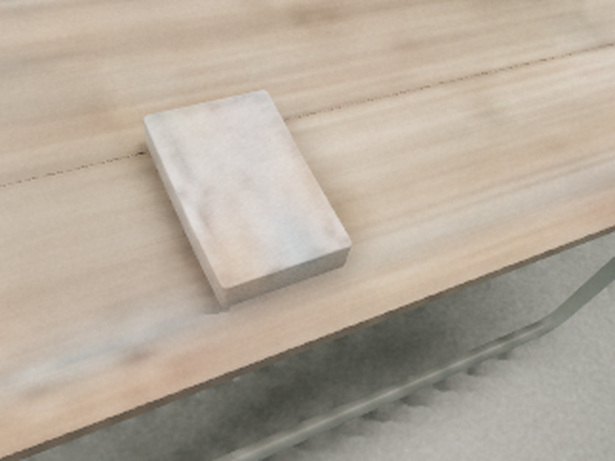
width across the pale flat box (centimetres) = 8
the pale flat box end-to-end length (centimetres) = 12
